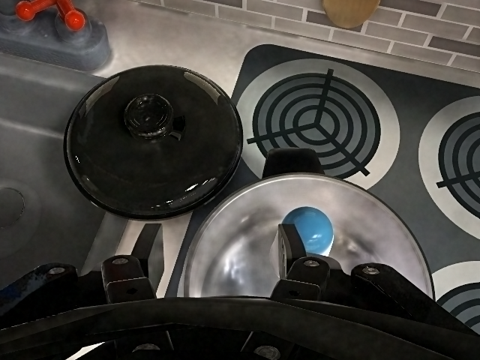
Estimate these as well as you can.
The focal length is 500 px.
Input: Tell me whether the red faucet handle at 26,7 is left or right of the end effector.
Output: left
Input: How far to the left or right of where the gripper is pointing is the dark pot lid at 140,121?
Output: left 5cm
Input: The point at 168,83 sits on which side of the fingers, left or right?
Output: left
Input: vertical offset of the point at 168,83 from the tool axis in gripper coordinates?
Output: up 5cm
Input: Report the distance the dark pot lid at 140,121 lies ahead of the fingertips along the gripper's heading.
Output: ~12cm
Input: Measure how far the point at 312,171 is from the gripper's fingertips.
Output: ~9cm
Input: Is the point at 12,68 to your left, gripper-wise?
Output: yes
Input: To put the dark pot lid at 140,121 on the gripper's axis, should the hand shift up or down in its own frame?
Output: up
